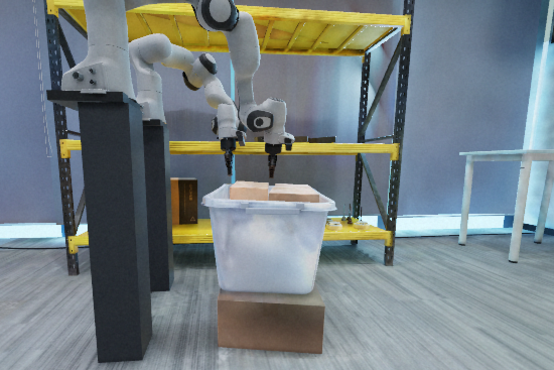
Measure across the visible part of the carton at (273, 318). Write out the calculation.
Real size ≈ 36.1 cm
Edge pixels: (217, 318), (324, 318)
Apparent size = 324 - 217 = 107 px
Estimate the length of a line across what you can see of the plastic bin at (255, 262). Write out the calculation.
Real size ≈ 37.2 cm
Edge pixels: (212, 236), (322, 242)
Apparent size = √((322 - 212)² + (242 - 236)²) = 110 px
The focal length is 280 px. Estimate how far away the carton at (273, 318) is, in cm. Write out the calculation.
Depth = focal length · real size / apparent size = 280 · 36.1 / 107 = 94.5 cm
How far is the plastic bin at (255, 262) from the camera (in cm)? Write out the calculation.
Depth = focal length · real size / apparent size = 280 · 37.2 / 110 = 94.7 cm
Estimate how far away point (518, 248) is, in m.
1.79
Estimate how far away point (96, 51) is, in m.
0.79
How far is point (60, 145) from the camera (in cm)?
148.7
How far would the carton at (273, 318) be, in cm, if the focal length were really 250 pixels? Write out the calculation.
Depth = focal length · real size / apparent size = 250 · 36.1 / 107 = 84.3 cm
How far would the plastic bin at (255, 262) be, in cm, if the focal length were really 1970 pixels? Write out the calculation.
Depth = focal length · real size / apparent size = 1970 · 37.2 / 110 = 666.2 cm
